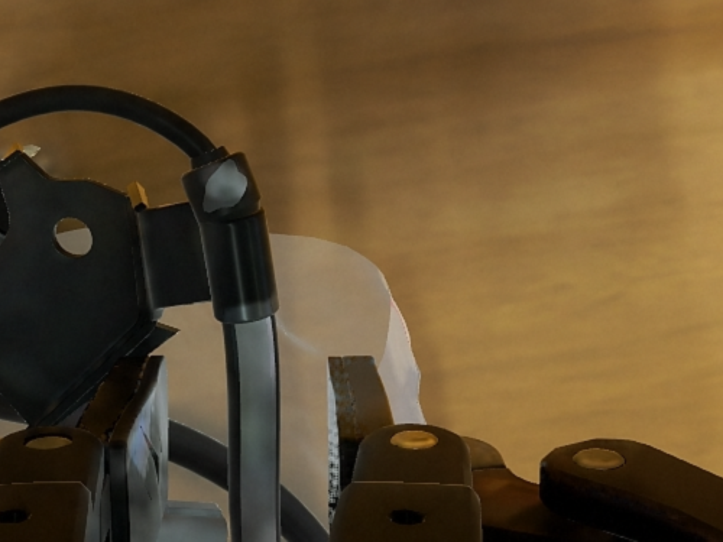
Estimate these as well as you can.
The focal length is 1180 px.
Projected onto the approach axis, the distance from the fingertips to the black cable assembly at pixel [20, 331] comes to 2.8 centimeters.
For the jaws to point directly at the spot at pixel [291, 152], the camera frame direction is up.
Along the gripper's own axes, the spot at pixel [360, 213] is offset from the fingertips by 2.0 centimeters right, 2.1 centimeters up and 6.6 centimeters forward.
